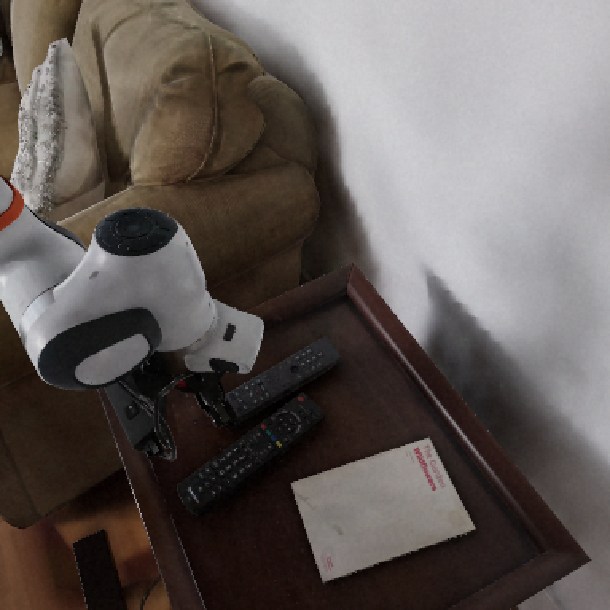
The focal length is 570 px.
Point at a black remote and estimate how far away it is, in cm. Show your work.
Pixel: (281, 430)
Endpoints: (184, 504), (316, 405)
Size in pixels = √((316 - 184)² + (504 - 405)²) = 165 px
Real size ≈ 20.9 cm
Depth = focal length × real size / size in pixels = 570 × 20.9 / 165 = 72.2 cm
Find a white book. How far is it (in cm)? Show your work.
Pixel: (375, 527)
Endpoints: (307, 533), (452, 484)
Size in pixels = √((452 - 307)² + (533 - 484)²) = 153 px
Real size ≈ 18.5 cm
Depth = focal length × real size / size in pixels = 570 × 18.5 / 153 = 68.9 cm
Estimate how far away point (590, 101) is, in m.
0.496
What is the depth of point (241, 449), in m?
0.727
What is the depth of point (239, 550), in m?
0.680
